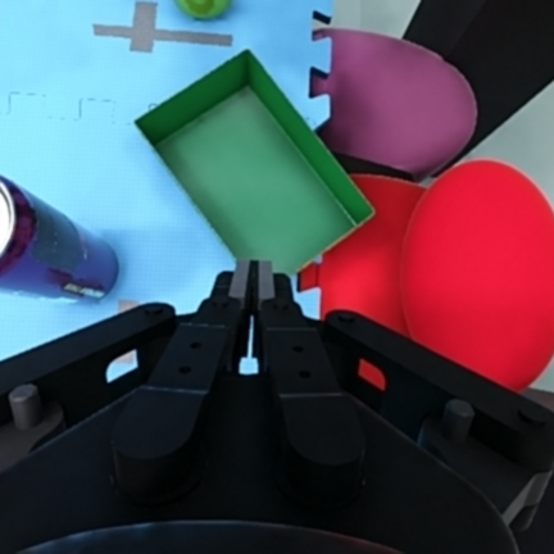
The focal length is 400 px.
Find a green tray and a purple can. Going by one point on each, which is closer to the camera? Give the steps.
Green tray: pixel (240, 198), depth ~ 33.7 cm
Purple can: pixel (13, 258), depth ~ 18.9 cm
Depths: 18.9 < 33.7
Answer: purple can
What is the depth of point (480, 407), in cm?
8.1
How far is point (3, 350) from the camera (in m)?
0.315
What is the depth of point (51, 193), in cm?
33.4
